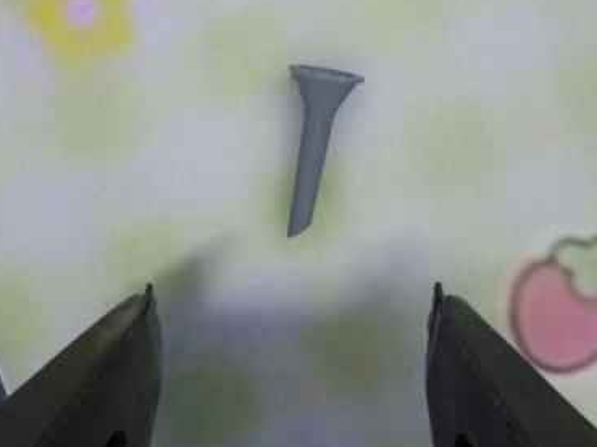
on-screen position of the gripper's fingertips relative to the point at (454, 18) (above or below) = Below
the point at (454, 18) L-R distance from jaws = Right 4.5 centimetres
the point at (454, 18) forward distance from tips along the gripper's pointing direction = 8.7 centimetres
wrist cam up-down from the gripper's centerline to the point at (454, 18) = Up 2.6 centimetres
